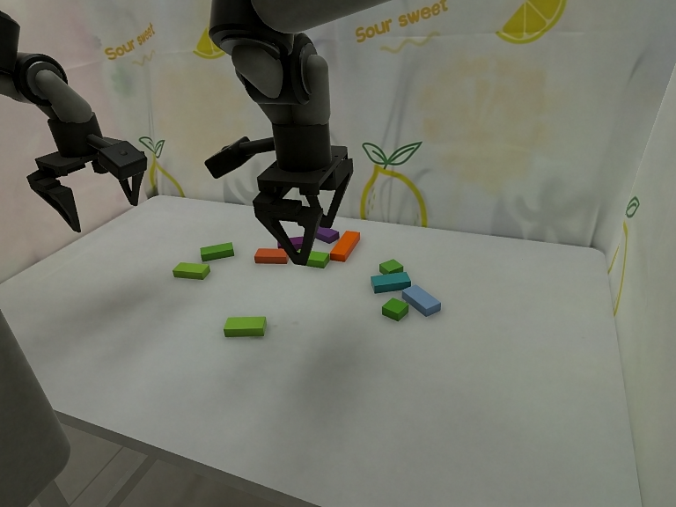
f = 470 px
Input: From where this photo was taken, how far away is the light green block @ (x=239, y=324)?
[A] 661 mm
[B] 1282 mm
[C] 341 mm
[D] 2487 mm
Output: [A] 661 mm
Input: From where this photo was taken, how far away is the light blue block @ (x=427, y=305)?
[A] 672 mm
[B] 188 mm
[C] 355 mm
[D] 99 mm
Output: [A] 672 mm
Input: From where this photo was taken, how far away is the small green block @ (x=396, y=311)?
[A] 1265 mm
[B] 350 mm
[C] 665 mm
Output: [C] 665 mm
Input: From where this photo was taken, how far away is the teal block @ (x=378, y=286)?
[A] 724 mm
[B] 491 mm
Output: [A] 724 mm
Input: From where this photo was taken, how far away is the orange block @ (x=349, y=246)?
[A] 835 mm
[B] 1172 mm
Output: [A] 835 mm
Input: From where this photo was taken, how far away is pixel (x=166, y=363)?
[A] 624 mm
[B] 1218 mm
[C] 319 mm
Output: [A] 624 mm
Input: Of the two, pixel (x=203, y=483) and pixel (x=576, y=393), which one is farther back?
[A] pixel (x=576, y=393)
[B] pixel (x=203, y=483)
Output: [B] pixel (x=203, y=483)
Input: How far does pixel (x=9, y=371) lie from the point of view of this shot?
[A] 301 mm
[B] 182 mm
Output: [A] 301 mm
